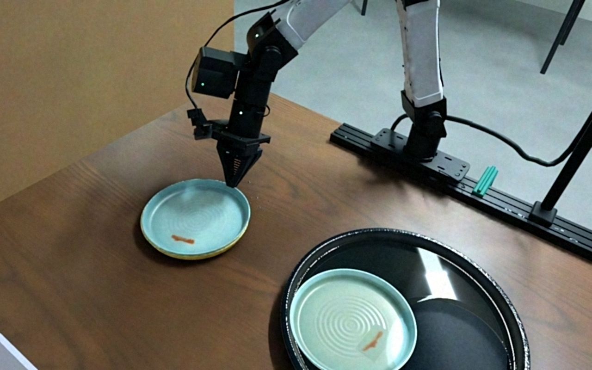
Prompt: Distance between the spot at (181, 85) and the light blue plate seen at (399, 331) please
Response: Approximately 72.7 centimetres.

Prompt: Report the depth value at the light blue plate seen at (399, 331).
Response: Approximately 67.9 centimetres.

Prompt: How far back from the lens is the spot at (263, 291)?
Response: Approximately 72.2 centimetres.

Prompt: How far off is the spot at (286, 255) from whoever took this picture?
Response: Approximately 78.1 centimetres.

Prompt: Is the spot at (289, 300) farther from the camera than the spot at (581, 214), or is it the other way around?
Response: The spot at (581, 214).

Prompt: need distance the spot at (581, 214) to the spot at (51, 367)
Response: Approximately 217.2 centimetres.

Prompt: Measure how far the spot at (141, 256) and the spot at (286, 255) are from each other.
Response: Approximately 23.7 centimetres.

